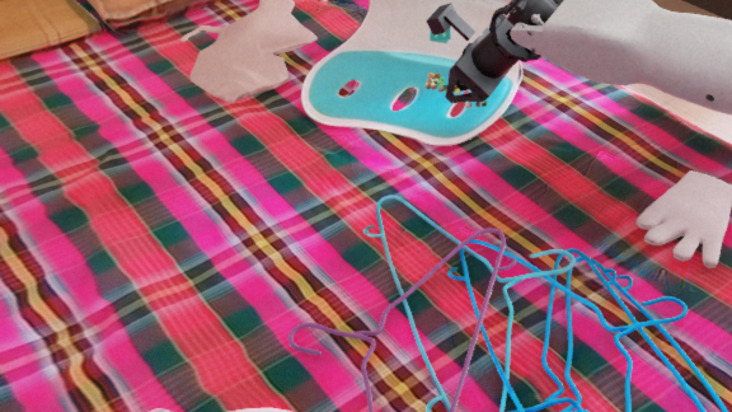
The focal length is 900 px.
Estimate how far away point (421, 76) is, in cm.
155.5
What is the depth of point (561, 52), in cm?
114.9
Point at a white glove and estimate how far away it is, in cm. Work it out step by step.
Pixel: (708, 197)
Edge pixels: (651, 204), (726, 227)
Apparent size = √((726 - 651)² + (227 - 204)²) = 78 px
Physical size ≈ 10.4 cm
Depth = focal length × physical size / apparent size = 900 × 10.4 / 78 = 120.0 cm
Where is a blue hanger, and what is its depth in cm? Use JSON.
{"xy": [552, 397], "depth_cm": 99.2}
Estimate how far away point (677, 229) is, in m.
1.224
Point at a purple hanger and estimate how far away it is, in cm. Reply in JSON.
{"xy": [366, 333], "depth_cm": 107.3}
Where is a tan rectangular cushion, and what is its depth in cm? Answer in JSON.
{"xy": [22, 19], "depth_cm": 166.9}
